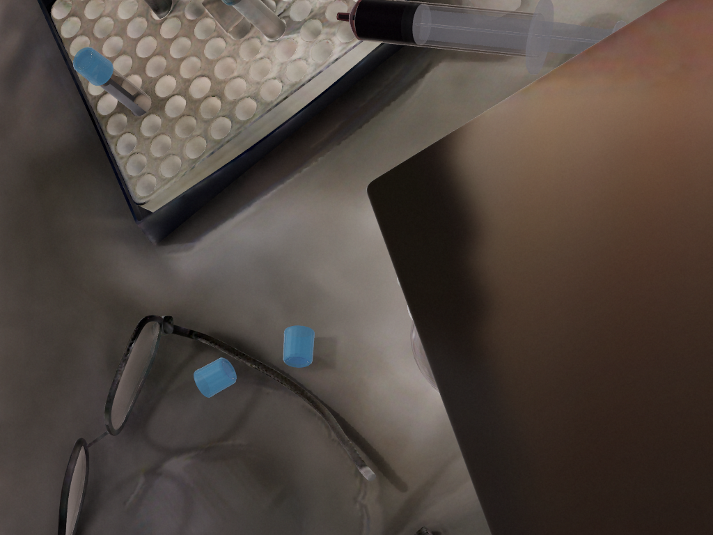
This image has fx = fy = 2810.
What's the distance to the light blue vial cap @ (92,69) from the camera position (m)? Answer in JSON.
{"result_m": 1.41}
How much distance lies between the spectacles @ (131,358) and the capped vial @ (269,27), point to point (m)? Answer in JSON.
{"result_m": 0.18}
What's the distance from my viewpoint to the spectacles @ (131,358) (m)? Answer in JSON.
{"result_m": 1.36}
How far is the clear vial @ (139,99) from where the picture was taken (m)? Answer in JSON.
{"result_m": 1.44}
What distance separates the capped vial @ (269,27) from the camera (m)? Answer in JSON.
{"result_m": 1.41}
